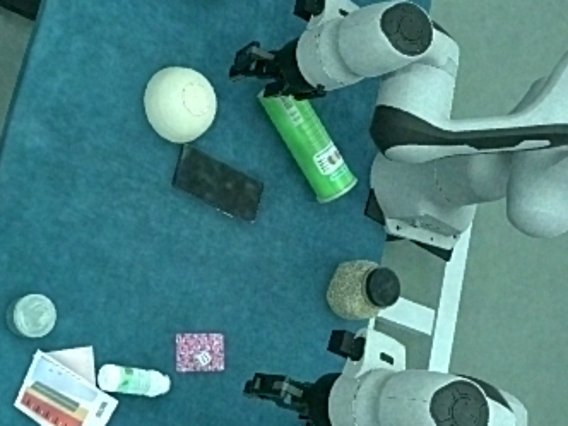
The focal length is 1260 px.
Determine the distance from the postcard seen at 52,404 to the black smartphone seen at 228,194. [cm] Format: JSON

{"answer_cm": 43}

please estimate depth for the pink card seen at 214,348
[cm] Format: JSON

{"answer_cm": 191}

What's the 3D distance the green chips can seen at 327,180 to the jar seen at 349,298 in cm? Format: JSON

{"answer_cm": 19}

